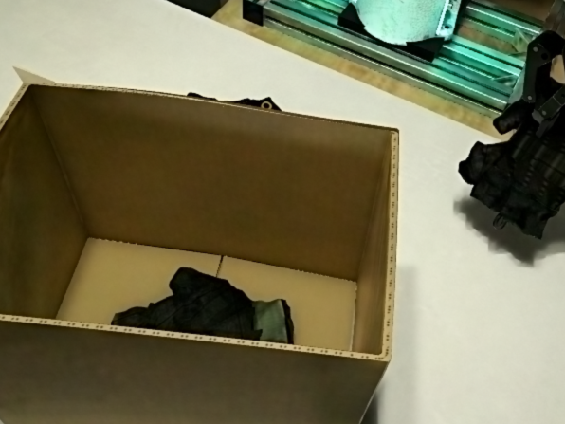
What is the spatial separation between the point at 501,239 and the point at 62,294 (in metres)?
0.45

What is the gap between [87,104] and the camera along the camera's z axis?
18.59 inches

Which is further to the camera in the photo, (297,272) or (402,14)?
(402,14)

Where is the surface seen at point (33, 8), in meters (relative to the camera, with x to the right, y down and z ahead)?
(-0.338, -0.277, 0.853)

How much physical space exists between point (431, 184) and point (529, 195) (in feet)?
0.46

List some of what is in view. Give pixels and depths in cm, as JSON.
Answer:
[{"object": "open-top box", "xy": [64, 147], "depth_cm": 51.5}]

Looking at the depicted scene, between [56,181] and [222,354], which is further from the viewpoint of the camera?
[56,181]

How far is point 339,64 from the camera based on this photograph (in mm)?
1025

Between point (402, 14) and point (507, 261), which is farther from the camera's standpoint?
point (402, 14)

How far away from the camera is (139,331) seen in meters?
0.34

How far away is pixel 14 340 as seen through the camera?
358mm

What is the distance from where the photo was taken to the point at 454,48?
1.00m

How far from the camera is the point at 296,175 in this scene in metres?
0.50

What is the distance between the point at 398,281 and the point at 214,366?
0.30m

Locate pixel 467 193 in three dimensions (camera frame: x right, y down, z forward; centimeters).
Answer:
(21.2, -2.1, 69.6)

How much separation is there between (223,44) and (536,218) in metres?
0.47

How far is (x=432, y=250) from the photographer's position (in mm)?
646

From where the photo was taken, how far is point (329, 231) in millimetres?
551
